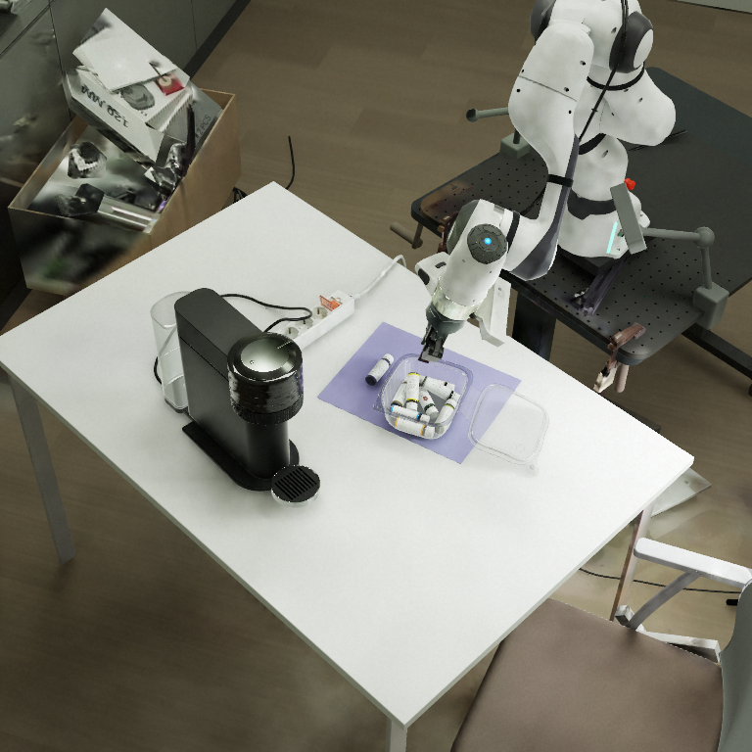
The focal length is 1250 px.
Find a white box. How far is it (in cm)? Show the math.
Location: (107, 56)
Edge pixels: (87, 32), (145, 81)
Size in pixels = √((145 - 87)² + (81 - 32)²) = 76 px
Physical size ≈ 22.0 cm
Depth = focal length · physical size / size in pixels = 1250 · 22.0 / 76 = 361.8 cm
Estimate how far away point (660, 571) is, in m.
3.112
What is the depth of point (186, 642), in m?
2.944
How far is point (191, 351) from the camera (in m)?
2.262
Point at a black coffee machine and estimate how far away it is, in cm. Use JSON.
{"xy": [247, 365], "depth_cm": 210.9}
